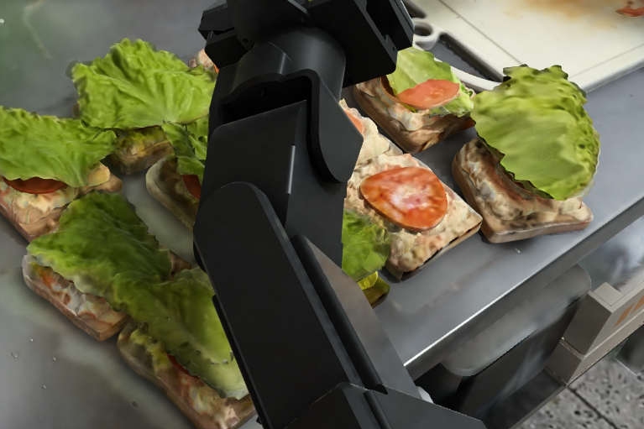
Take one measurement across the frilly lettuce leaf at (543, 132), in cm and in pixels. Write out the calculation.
Actual size ~ 8.4 cm
Edges: (503, 167), (585, 97)
Size in the image = sqrt((585 - 503)**2 + (167 - 97)**2) = 108 px
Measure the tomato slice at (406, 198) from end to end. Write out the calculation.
Actual size ~ 6.4 cm
Edges: (361, 198), (446, 198)
Size in the image = 446 - 361 = 85 px
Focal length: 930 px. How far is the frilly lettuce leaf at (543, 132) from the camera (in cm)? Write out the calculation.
Distance from the camera = focal length * actual size / size in the image = 930 * 8.4 / 108 = 72.3 cm
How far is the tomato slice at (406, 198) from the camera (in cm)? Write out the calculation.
Distance from the camera = focal length * actual size / size in the image = 930 * 6.4 / 85 = 70.0 cm
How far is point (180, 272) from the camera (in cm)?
62.3
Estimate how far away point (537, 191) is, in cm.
69.2
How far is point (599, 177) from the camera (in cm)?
76.7
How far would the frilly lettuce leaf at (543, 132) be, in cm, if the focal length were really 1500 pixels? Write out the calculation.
Distance from the camera = focal length * actual size / size in the image = 1500 * 8.4 / 108 = 116.7 cm
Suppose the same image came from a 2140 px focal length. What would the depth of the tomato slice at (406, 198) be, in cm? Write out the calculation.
Distance from the camera = focal length * actual size / size in the image = 2140 * 6.4 / 85 = 161.1 cm
